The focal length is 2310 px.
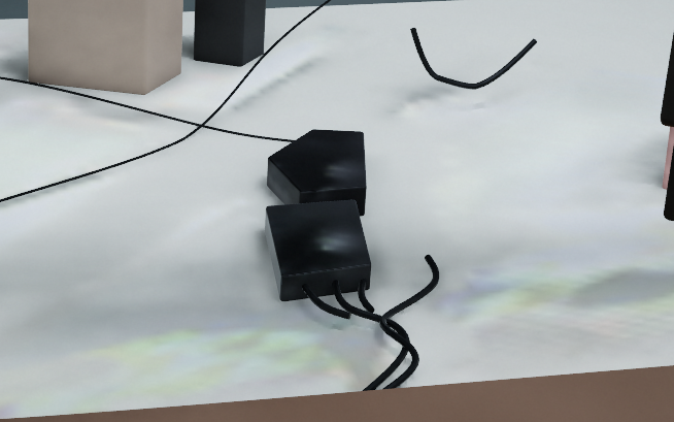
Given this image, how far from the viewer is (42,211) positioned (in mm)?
1763

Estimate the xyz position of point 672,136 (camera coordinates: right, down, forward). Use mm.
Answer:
(266, -59, 1835)

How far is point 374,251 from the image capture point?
5.693ft

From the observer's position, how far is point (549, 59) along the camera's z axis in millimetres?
2081

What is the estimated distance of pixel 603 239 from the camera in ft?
5.816

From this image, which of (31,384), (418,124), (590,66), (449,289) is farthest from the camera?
(590,66)

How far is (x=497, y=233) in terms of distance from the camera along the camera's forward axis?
5.813 ft

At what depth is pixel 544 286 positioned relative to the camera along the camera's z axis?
170.1 centimetres

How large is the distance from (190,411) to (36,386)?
110 mm

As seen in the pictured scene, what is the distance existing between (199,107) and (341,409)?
49.4cm

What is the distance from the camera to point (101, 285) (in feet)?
5.464

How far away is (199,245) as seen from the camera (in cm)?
172.8

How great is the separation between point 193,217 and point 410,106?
0.930 feet

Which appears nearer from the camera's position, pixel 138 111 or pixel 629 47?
pixel 138 111

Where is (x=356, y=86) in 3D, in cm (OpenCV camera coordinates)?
(1.7, -10.8, 200.4)

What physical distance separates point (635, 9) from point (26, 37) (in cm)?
57.9

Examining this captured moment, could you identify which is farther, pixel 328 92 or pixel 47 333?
pixel 328 92
